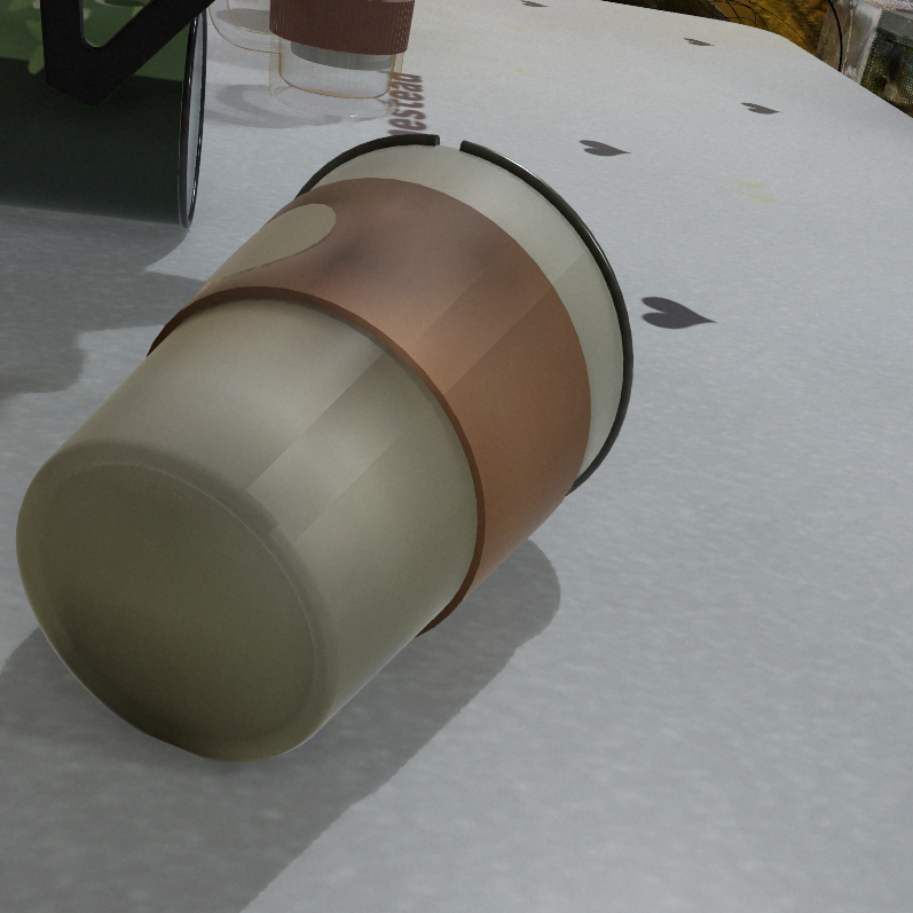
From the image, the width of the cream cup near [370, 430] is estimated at 67 mm.
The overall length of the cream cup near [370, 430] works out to 119 mm.
